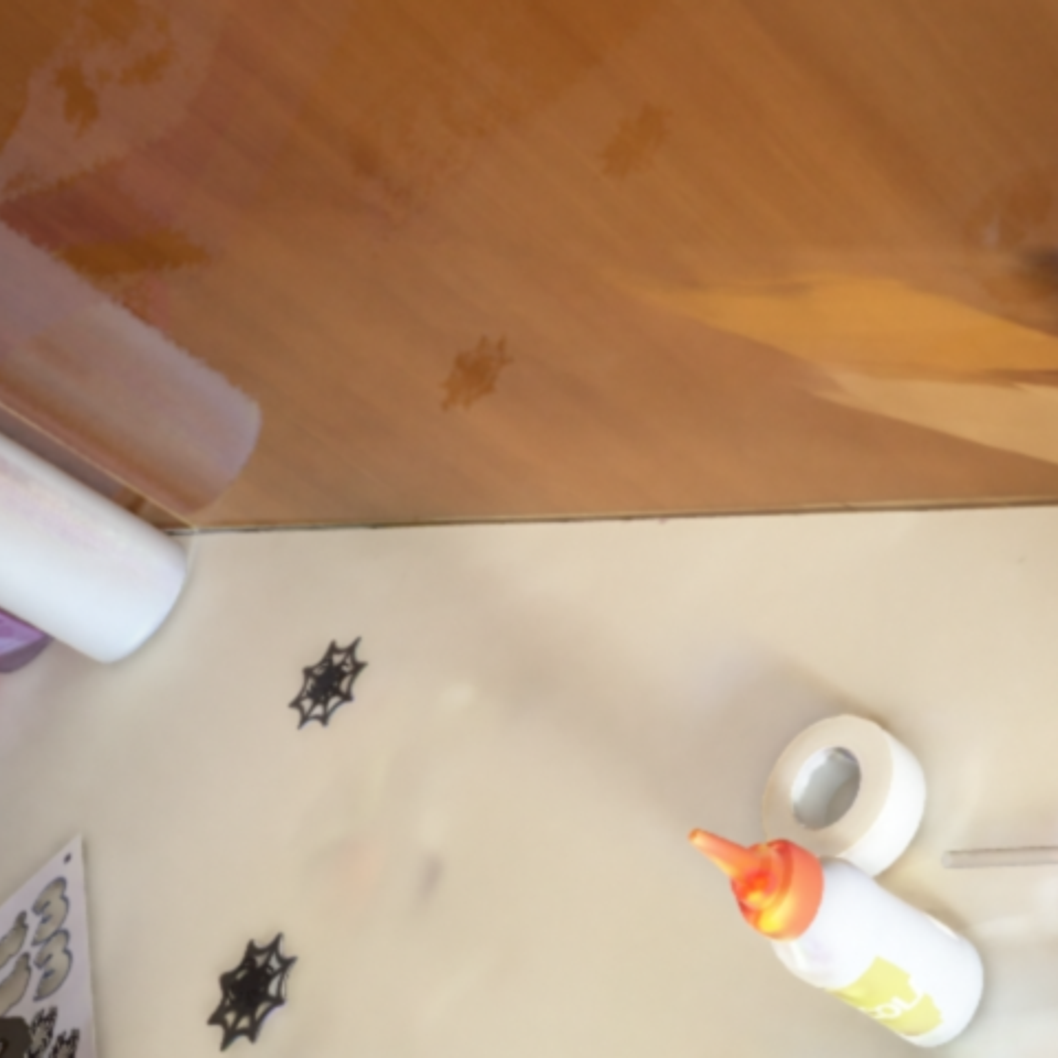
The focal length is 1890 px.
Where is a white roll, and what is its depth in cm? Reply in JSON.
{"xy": [14, 508], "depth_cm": 119.4}
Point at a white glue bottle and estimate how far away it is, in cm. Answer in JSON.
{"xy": [845, 959], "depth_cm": 67.1}
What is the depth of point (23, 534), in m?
1.200
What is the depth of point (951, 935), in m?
0.724
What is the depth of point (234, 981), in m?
1.015
